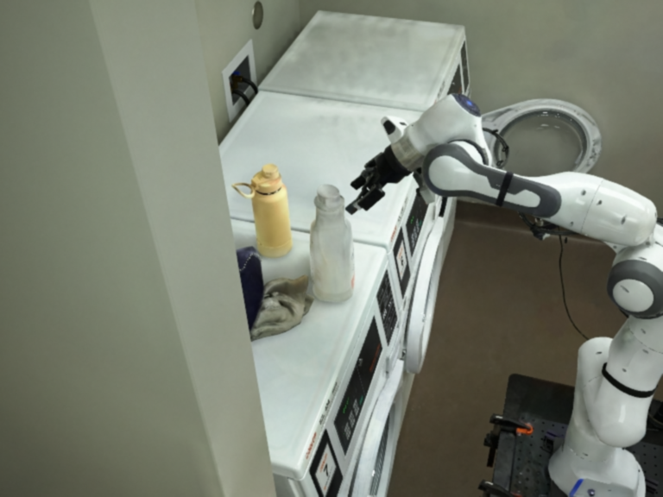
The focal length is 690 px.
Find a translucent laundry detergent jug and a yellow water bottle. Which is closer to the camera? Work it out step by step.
Translucent laundry detergent jug: pixel (331, 233), depth ≈ 157.7 cm
Yellow water bottle: pixel (278, 230), depth ≈ 176.9 cm
Depths: 157.7 < 176.9
Closer to the camera: translucent laundry detergent jug
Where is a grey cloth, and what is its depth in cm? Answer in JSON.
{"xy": [280, 317], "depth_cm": 164.7}
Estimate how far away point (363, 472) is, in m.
1.744
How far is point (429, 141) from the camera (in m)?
1.380
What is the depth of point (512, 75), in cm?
304.9
